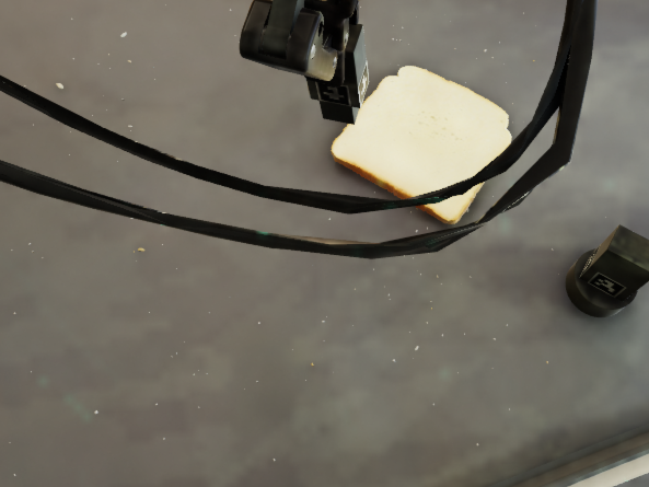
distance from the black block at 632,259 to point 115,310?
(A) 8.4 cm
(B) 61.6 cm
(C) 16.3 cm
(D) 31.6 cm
D
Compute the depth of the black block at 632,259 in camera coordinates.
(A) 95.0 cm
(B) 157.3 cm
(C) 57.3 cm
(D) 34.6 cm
D
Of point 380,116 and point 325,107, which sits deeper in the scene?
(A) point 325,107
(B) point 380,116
B
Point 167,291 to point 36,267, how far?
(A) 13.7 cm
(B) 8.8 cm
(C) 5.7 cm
B
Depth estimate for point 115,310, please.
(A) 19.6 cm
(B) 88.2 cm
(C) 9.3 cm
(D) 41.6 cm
D
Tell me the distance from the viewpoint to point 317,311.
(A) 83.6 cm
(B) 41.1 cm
B
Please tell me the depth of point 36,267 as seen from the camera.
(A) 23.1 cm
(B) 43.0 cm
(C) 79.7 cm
B
